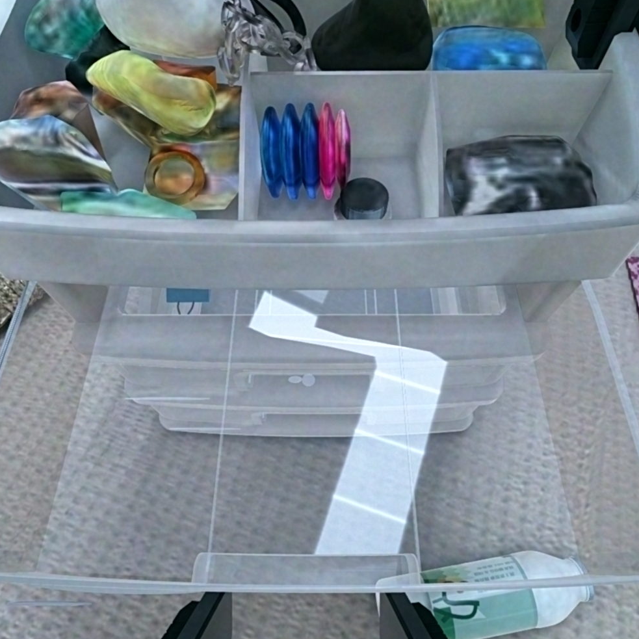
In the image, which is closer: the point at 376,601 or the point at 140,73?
the point at 140,73

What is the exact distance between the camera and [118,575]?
27.5 centimetres

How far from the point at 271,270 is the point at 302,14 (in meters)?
0.103

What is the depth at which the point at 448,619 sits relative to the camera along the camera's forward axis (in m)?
0.233

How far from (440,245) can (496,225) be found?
0.055ft

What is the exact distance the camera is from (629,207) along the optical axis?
0.438 feet

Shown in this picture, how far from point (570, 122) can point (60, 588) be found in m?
0.241

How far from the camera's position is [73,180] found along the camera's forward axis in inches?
5.69

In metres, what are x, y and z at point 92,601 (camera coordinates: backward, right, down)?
(-0.269, -0.133, 0.165)

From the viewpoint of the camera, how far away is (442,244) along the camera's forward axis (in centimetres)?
13.3

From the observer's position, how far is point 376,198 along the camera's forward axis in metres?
0.149

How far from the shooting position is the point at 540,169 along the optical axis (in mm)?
155

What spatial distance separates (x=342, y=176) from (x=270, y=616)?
250mm

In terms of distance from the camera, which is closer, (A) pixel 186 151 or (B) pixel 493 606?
(A) pixel 186 151

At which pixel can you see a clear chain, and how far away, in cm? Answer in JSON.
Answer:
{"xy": [234, 44], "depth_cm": 14.2}

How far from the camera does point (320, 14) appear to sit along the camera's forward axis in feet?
0.566

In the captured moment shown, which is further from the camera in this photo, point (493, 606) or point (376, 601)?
point (376, 601)

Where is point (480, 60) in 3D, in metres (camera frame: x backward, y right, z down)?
(-0.156, 0.055, -0.088)
